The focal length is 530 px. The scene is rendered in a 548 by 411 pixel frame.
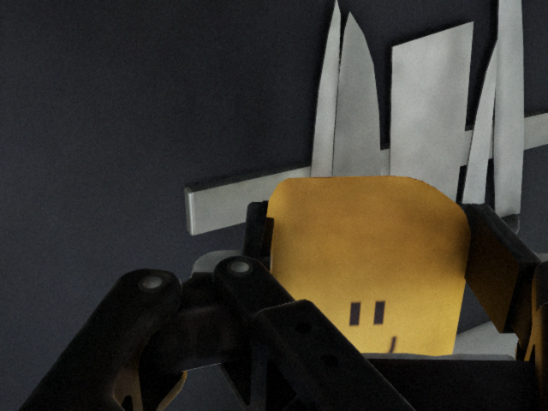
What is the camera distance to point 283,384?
0.101 metres

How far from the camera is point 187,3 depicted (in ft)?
0.997

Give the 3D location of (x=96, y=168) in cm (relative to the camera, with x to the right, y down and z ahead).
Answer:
(-10.8, -2.3, 32.6)

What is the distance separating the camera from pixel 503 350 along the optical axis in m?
0.606

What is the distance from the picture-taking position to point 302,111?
376 millimetres

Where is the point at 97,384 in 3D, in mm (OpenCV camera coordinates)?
(-28, 29, 85)

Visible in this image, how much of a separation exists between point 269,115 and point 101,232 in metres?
0.136

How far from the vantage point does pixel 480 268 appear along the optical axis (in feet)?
0.495

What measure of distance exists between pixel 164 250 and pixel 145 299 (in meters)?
0.275

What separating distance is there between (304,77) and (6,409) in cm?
31.5

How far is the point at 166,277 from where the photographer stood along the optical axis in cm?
11.5

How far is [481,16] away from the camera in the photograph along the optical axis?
410 mm

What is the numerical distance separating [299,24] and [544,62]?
0.254 meters

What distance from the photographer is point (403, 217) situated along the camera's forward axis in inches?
5.96

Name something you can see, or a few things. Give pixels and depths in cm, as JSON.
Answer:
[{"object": "cleaver", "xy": [439, 98], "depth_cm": 41.1}, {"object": "slicing knife", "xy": [509, 205], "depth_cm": 52.6}, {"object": "kitchen knife", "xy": [470, 195], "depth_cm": 48.9}]

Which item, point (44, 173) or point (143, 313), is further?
point (44, 173)

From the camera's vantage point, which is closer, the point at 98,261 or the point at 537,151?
the point at 98,261

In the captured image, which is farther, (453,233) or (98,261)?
(98,261)
